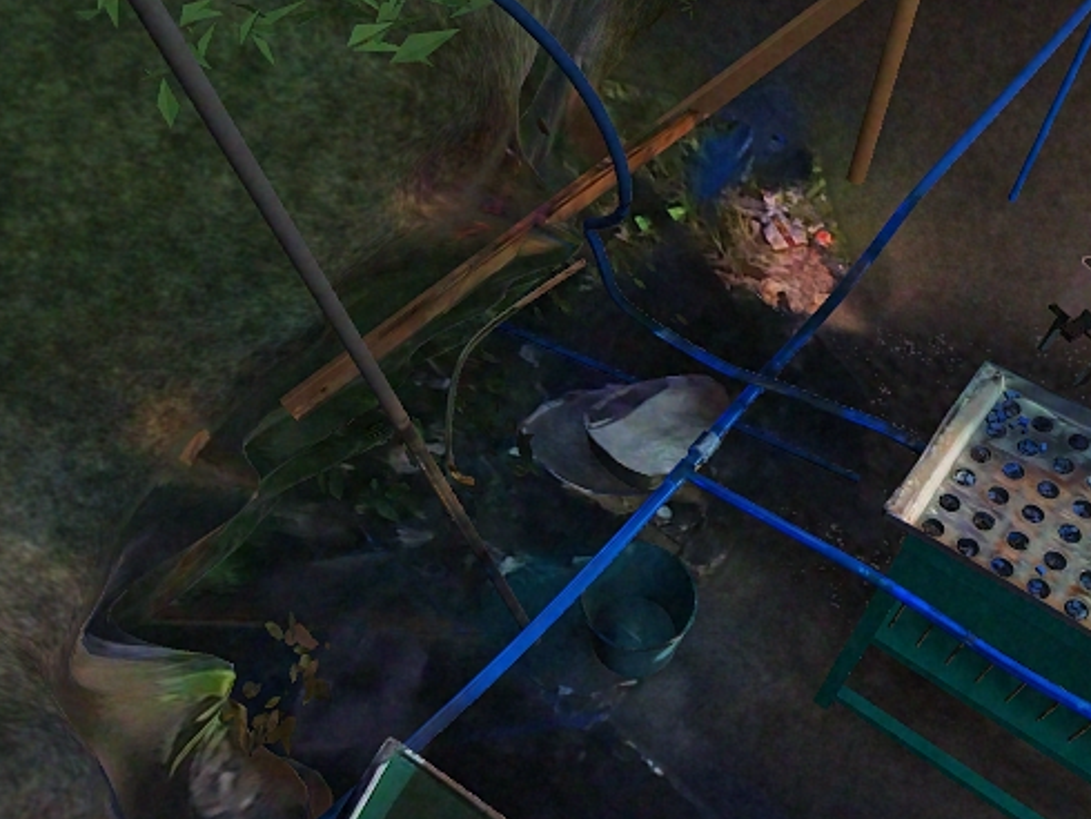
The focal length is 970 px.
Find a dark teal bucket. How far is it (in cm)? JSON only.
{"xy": [655, 593], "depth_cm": 232.7}
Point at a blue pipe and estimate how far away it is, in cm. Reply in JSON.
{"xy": [499, 666], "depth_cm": 159.6}
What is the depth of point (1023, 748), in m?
2.129
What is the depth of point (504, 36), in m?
1.830
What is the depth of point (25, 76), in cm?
130.5
